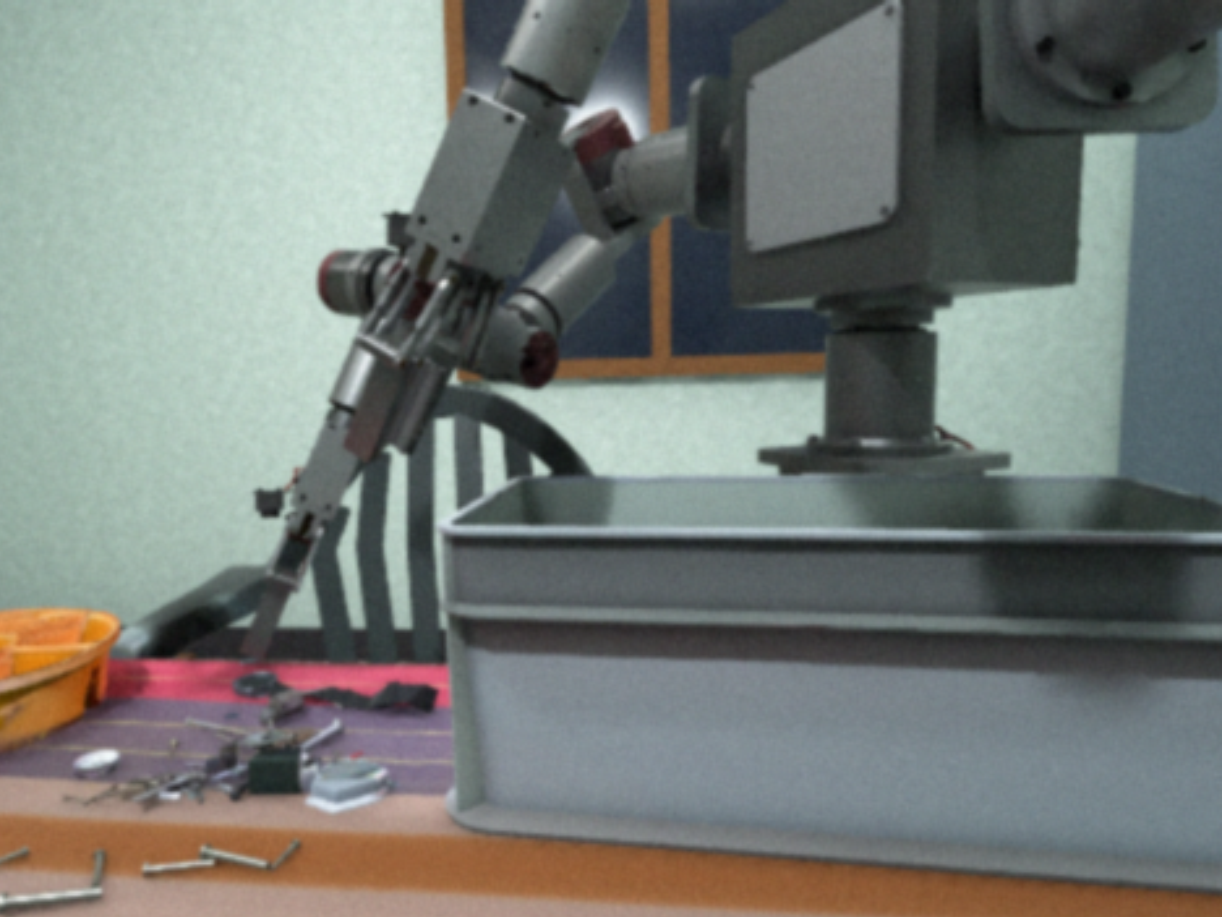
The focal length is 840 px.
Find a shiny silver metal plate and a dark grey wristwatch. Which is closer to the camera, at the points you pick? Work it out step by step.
Shiny silver metal plate: pixel (351, 790), depth ≈ 49.8 cm
Dark grey wristwatch: pixel (411, 696), depth ≈ 62.2 cm
Compare the depths: 49.8 < 62.2
Answer: shiny silver metal plate
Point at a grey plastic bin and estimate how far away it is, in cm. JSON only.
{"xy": [1191, 698], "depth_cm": 40.2}
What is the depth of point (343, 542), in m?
2.626
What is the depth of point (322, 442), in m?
0.734
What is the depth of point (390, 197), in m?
2.481
